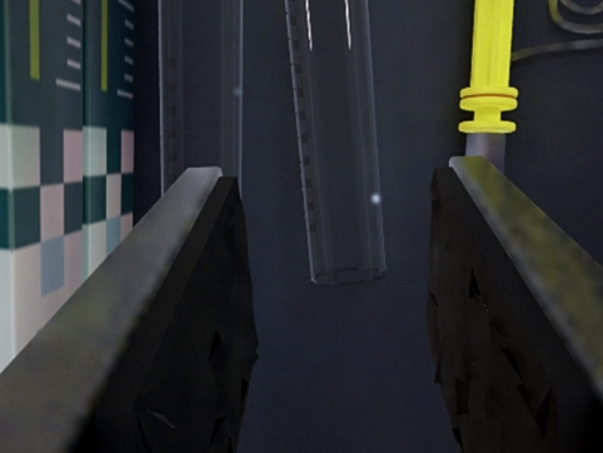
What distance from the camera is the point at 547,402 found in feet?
0.109

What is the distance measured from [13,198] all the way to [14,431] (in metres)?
0.083

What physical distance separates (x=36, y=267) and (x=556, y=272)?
9.7cm

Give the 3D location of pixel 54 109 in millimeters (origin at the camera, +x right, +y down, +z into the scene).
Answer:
(-45, -21, 119)

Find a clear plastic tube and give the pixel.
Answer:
(354,214)

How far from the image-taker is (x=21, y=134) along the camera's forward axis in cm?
10.7

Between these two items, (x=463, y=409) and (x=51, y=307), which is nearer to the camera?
(x=463, y=409)

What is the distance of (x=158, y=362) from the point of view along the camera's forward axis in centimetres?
3.8

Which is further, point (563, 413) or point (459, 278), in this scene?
point (459, 278)

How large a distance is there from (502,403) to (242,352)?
0.107ft

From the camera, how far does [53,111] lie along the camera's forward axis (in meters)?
0.118

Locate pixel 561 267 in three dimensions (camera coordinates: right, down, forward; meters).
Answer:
(0.019, 0.003, 0.044)

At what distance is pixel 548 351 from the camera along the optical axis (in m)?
0.036

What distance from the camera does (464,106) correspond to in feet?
0.489

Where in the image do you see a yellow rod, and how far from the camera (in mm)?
[484,98], 143 mm

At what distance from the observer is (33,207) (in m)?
0.112

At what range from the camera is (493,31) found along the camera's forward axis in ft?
0.476

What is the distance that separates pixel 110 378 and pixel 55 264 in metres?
0.094
